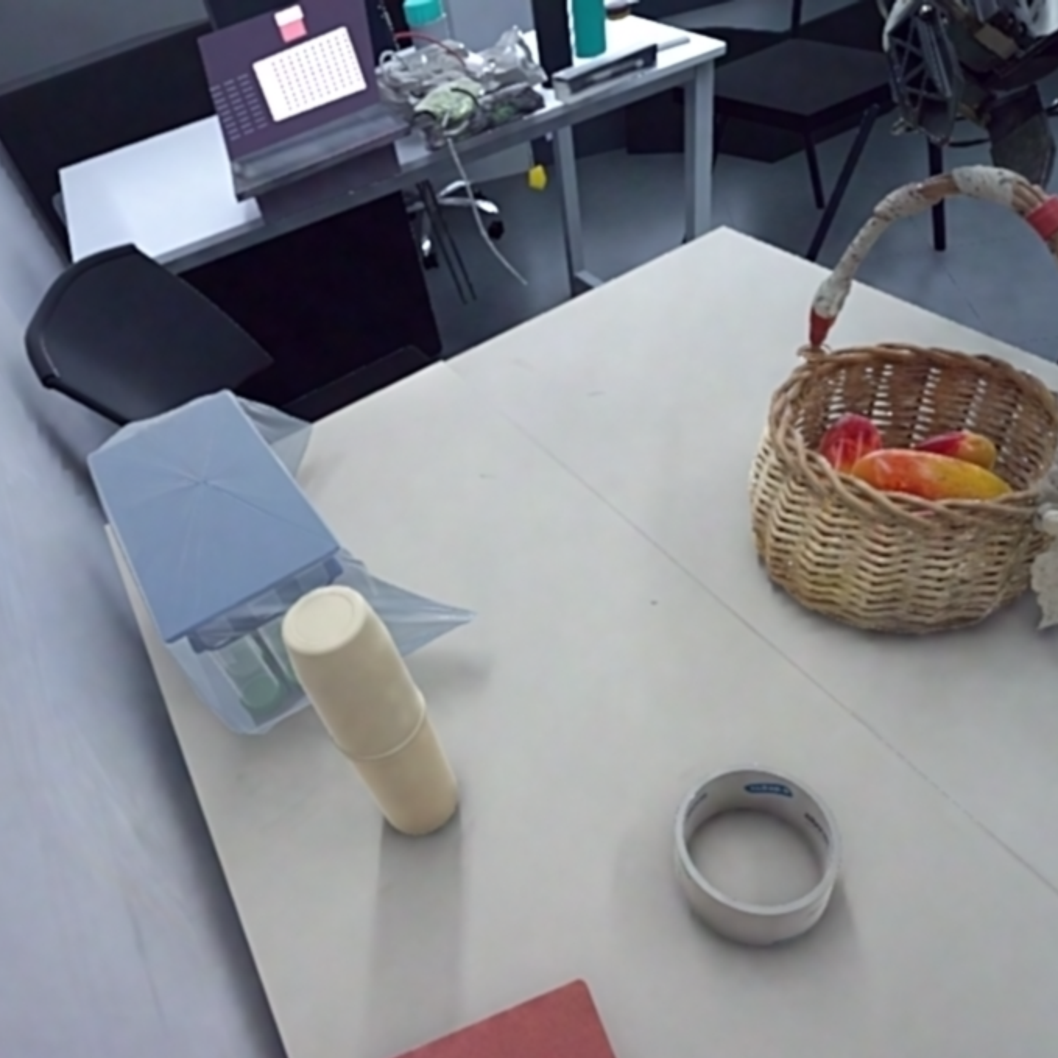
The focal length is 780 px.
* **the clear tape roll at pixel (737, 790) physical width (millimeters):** 85
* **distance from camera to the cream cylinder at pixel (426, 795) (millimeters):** 481
